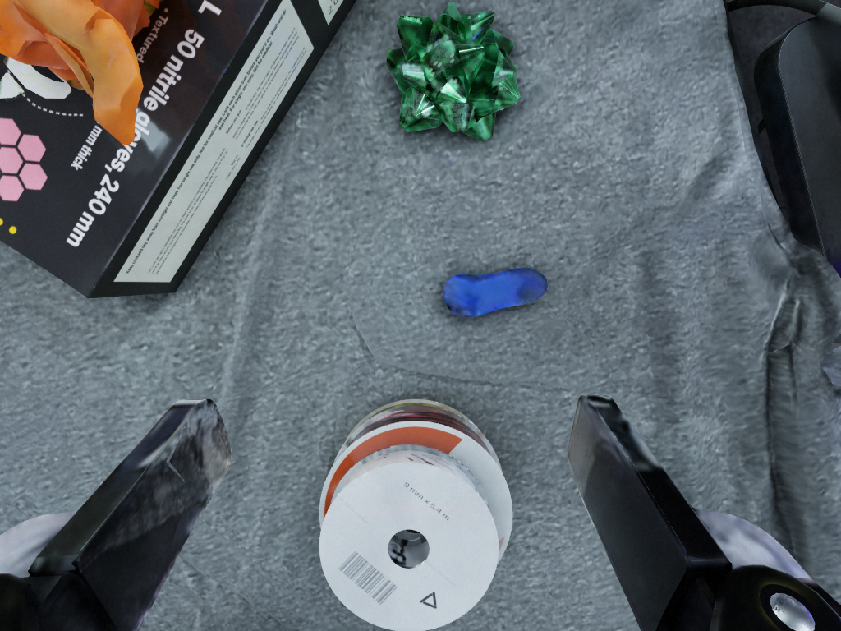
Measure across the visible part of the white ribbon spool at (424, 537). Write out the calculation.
Physical size: about 8.1 cm
Endpoints: (319, 537), (497, 537)
Size in pixels = 497 - 319 = 178 px
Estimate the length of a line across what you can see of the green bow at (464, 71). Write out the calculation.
Physical size: about 6.6 cm
Endpoints: (395, 81), (514, 64)
Size in pixels = sqrt((514 - 395)^2 + (81 - 64)^2) = 120 px
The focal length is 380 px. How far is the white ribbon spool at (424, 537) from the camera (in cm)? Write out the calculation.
Distance = focal length * physical size / size in pixels = 380 * 8.1 / 178 = 17.3 cm
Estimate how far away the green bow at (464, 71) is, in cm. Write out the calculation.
Distance = focal length * physical size / size in pixels = 380 * 6.6 / 120 = 20.9 cm
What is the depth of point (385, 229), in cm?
22.5
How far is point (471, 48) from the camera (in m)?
0.18
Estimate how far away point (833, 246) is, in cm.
22.1
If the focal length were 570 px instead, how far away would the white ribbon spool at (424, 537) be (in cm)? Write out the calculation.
Distance = focal length * physical size / size in pixels = 570 * 8.1 / 178 = 25.9 cm
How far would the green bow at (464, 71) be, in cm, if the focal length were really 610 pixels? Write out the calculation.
Distance = focal length * physical size / size in pixels = 610 * 6.6 / 120 = 33.5 cm
